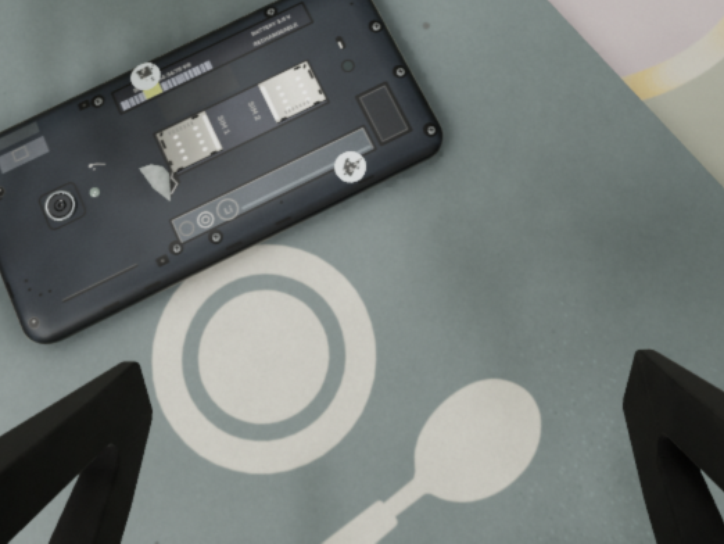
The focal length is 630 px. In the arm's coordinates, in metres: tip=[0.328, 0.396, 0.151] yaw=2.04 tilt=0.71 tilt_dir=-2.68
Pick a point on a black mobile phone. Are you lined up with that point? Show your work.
Black mobile phone: at (230, 185)
Where the gripper would land if it went straight down: (386, 366)
Offset right in the picture ~ -0.051 m
Offset up in the picture ~ 0.058 m
Picture right, in the arm's axes = (cos(yaw), sin(yaw)) = (cos(2.04), sin(2.04)) = (-0.452, 0.892)
Picture up, in the arm's axes = (-sin(yaw), cos(yaw)) = (-0.892, -0.452)
Move = offset right * picture right + offset up * picture up = -0.051 * (-0.452, 0.892) + 0.058 * (-0.892, -0.452) = (-0.029, -0.072) m
Goal = tip + move = (0.328, 0.396) + (-0.029, -0.072) = (0.299, 0.324) m
Distance to move = sqrt((-0.029)**2 + (-0.072)**2) = 0.078 m
Lined up (within 0.02 m)? 0.078 >= 0.02, so no
